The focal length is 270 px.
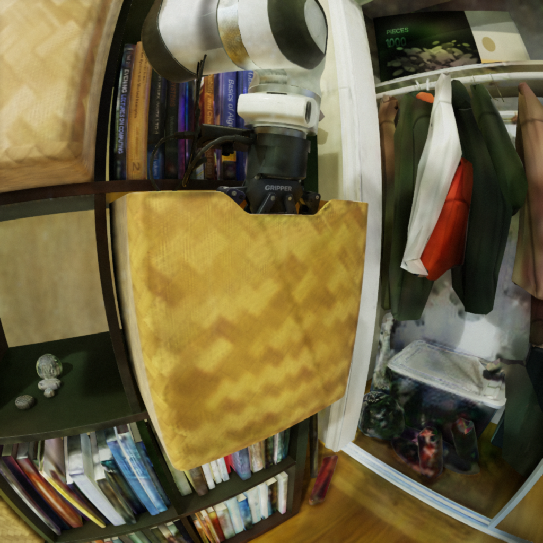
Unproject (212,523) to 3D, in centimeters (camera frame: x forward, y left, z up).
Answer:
(52.8, 17.0, -73.4)

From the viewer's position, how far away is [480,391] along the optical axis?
2.621 feet

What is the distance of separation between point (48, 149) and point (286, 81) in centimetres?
22.7

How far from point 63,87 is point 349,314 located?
1.321 ft

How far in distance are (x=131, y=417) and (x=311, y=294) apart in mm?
342

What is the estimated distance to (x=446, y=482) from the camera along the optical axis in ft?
2.39

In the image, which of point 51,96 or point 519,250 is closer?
point 51,96

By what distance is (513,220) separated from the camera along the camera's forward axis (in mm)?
888

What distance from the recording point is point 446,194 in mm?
649

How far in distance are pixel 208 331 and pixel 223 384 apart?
0.223 feet

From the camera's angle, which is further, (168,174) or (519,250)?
(519,250)

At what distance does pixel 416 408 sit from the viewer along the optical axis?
42.05 inches

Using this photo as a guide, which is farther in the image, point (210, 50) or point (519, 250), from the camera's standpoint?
point (519, 250)

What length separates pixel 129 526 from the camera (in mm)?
357

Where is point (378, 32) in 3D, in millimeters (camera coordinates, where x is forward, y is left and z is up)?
(932, -556, 1245)

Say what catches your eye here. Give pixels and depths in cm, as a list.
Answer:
- tan basket (228,352): 26.3 cm
- dark red slab (327,463): 92.6 cm

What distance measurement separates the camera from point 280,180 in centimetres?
30.5

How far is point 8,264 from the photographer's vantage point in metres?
0.47
